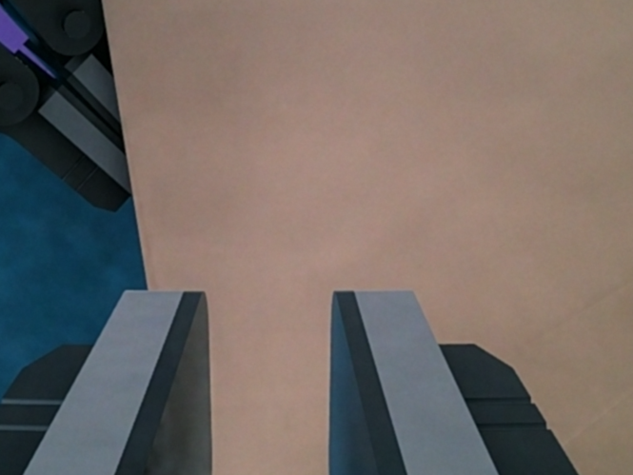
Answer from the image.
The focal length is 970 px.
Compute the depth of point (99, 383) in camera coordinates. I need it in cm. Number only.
6.4
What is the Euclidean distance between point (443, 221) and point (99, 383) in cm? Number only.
14.4
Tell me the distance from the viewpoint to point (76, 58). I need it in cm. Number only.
18.0
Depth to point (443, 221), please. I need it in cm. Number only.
20.2
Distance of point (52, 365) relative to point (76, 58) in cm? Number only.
11.5
